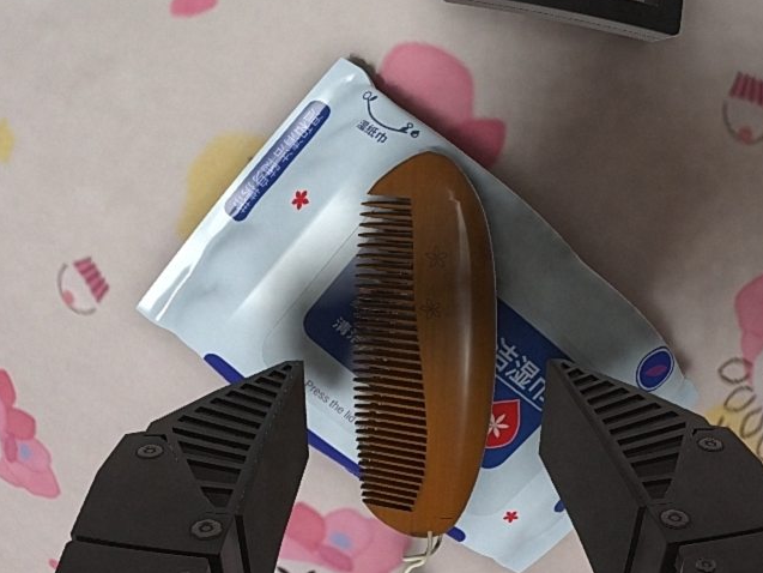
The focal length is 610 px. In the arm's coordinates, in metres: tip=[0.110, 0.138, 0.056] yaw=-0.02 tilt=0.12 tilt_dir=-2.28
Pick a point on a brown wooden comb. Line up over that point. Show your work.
Brown wooden comb: at (449, 363)
Spot straight below the gripper: (426, 377)
Offset right in the image: about 0.007 m
Offset up in the image: about 0.004 m
Image right, in the arm's axes = (cos(yaw), sin(yaw)) = (cos(-0.02), sin(-0.02)) = (1.000, -0.020)
Image up, in the arm's axes = (-sin(yaw), cos(yaw)) = (0.020, 1.000)
Move = offset right * image right + offset up * image up = 0.007 * (1.000, -0.020) + 0.004 * (0.020, 1.000) = (0.007, 0.004) m
Target = tip + move = (0.110, 0.138) + (0.007, 0.004) = (0.117, 0.142) m
Distance to move = sqrt(0.007^2 + 0.004^2) = 0.008 m
Lined up already (within 0.02 m)? 0.008 < 0.02, so yes
